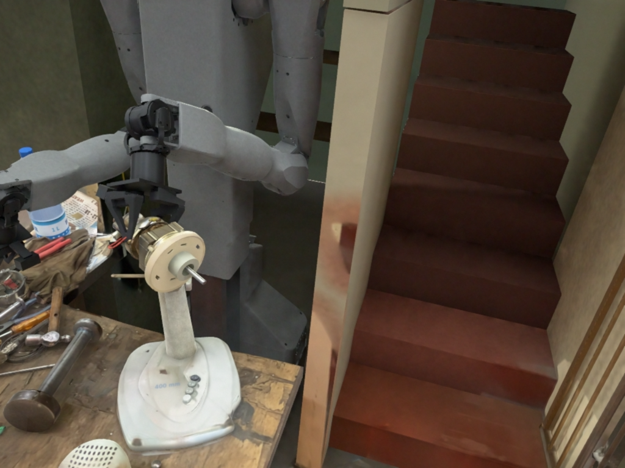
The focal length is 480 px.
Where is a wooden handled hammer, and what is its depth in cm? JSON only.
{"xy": [55, 321], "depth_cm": 106.6}
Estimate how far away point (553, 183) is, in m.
2.141
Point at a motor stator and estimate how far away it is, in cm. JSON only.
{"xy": [155, 234], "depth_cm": 78.1}
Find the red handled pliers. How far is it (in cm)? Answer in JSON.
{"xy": [43, 250], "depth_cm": 128.1}
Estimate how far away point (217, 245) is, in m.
1.319
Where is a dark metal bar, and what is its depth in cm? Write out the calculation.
Pixel: (27, 417)
Edges: (17, 428), (102, 329)
Span in the image = √((102 − 17)² + (428 − 329)²) = 130 px
Actual span ≈ 24.7 cm
Distance = focal length × actual span / span in the image = 480 × 24.7 / 130 = 91.2 cm
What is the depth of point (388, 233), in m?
2.098
